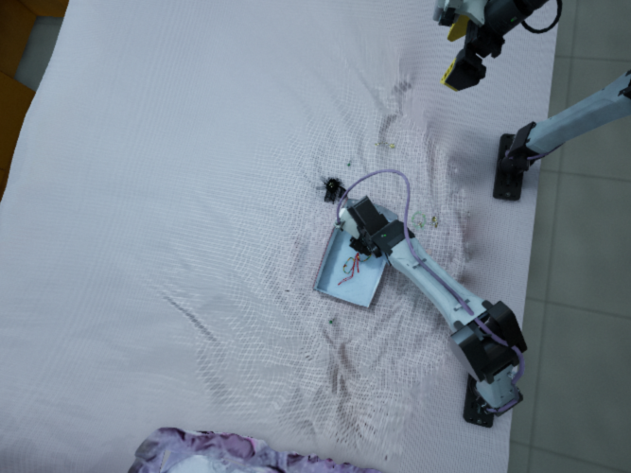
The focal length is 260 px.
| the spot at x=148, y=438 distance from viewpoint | 67.2cm |
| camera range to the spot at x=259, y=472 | 64.4cm |
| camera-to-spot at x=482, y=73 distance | 46.1cm |
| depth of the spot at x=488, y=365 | 38.3cm |
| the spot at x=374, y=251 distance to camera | 52.1cm |
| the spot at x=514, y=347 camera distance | 37.9cm |
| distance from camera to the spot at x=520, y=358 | 38.4cm |
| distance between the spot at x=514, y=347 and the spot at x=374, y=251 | 27.1cm |
